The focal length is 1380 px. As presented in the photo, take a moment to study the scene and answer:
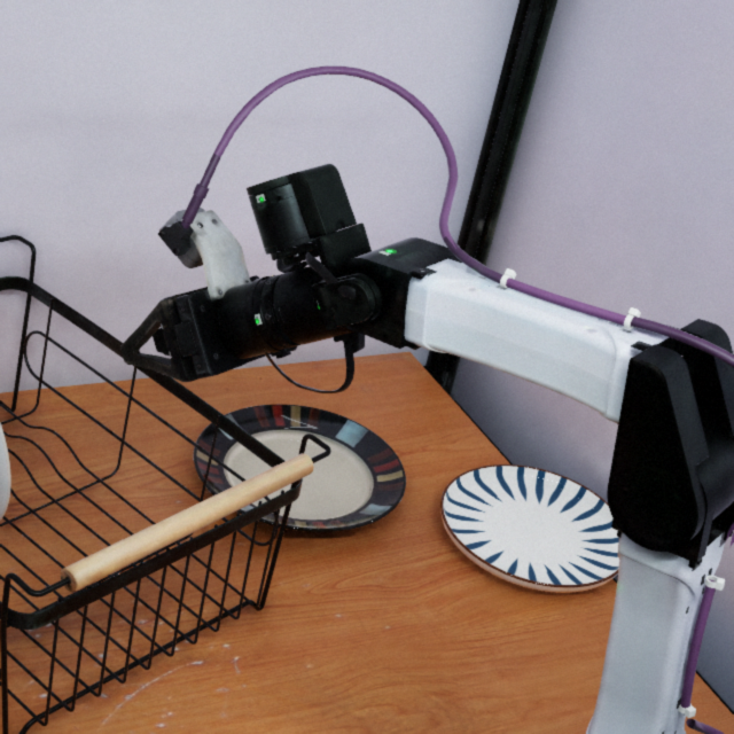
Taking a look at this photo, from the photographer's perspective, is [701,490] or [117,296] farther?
[117,296]

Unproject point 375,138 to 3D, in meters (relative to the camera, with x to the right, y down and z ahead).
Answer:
(0.010, -0.256, 1.542)

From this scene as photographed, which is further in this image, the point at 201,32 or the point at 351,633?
the point at 201,32

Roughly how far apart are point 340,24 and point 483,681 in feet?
2.246

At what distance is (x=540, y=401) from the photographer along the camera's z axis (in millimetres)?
1610

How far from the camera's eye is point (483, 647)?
1.290 metres

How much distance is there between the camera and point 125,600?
1254 mm

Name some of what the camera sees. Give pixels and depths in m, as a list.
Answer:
- black wire dish rack [278, 473]: 1.121 m
- white plate [502, 533]: 1.435 m

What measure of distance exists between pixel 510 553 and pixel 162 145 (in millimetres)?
552

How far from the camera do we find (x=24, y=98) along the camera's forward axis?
133.1 cm

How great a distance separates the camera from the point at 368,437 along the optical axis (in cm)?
151.1

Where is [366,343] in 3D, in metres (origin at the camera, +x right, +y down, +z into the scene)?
(-0.001, -0.029, 1.703)

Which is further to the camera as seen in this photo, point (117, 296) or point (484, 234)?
point (484, 234)

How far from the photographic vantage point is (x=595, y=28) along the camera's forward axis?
4.805ft

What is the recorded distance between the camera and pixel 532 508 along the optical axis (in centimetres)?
148.3

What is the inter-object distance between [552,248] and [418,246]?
0.596 metres

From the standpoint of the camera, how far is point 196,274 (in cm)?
153.4

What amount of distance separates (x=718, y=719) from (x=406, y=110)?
2.376 ft
